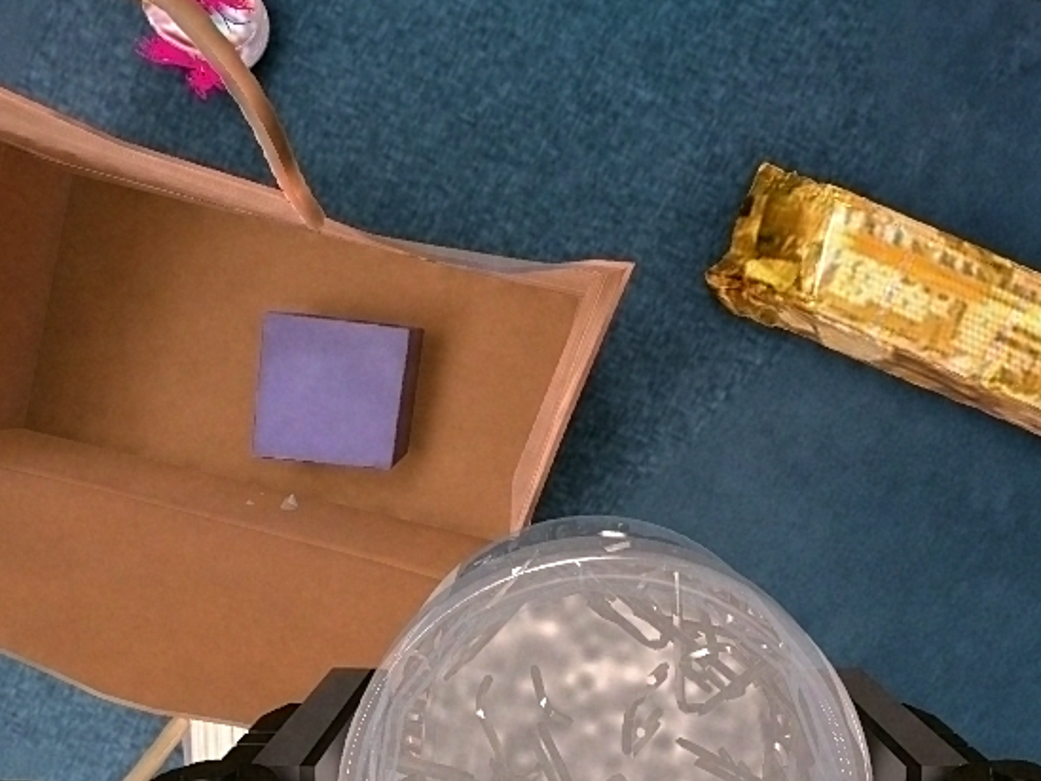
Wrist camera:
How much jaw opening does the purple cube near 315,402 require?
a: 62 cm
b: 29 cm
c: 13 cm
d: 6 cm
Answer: d
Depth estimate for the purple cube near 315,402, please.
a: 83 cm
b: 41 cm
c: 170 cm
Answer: b
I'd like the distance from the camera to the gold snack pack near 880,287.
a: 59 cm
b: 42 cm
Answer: b
